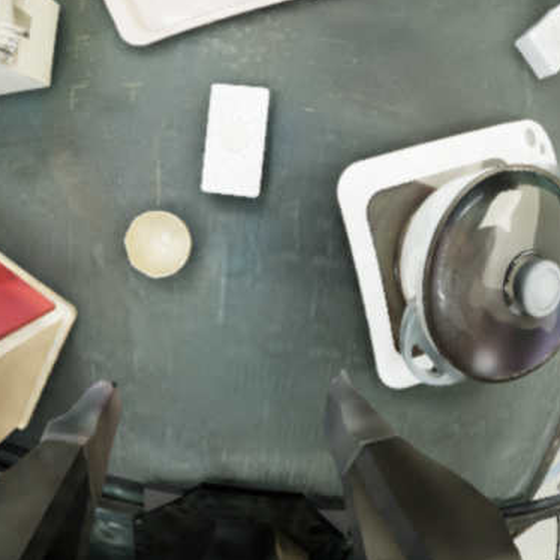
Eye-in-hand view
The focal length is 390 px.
> Estimate how far pixel 437,126 lies from pixel 172,135 in the physical scene. Use a full sentence.
Taking depth into account, pixel 172,135 and pixel 437,126 are 19.0 centimeters apart.
> What's the camera's distance to the smoked pot lid near 505,253? Use a full sentence.
The depth of the smoked pot lid near 505,253 is 16.8 centimeters.
> Checking: how far is pixel 172,135 from my camera right now? Use a full sentence.
The camera sees pixel 172,135 at a depth of 24.7 centimeters.
> Tell me the distance between pixel 217,324 and the smoked pot lid near 505,253. Use a full sentence.
distance from pixel 217,324 to the smoked pot lid near 505,253 is roughly 19.4 centimeters
> need distance pixel 255,12 to pixel 538,56
Use a full sentence.
The real-world distance between pixel 255,12 and pixel 538,56 is approximately 22.3 centimeters.
